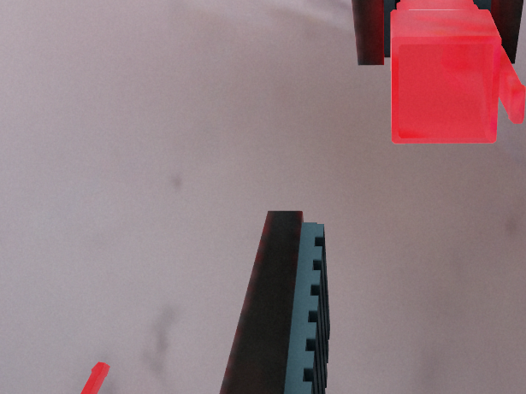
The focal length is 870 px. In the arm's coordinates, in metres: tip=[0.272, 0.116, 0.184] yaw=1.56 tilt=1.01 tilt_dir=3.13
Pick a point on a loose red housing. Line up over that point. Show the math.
Loose red housing: at (434, 96)
Spot straight below the gripper: (422, 348)
Error right in the image ≈ 0.000 m
Error up in the image ≈ 0.035 m
Image right, in the arm's axes = (cos(yaw), sin(yaw)) = (cos(1.56), sin(1.56)) = (0.011, 1.000)
Image up, in the arm's axes = (-sin(yaw), cos(yaw)) = (-1.000, 0.011)
Move = error right × image right + error up × image up = 0.000 × (0.011, 1.000) + 0.035 × (-1.000, 0.011) = (-0.035, 0.000) m
New position = tip + move = (0.272, 0.116) + (-0.035, 0.000) = (0.237, 0.116) m
Length of the move = √((-0.035)² + 0.000²) = 0.035 m
Already lined up (within 0.02 m)? 0.035 ≥ 0.02, so no
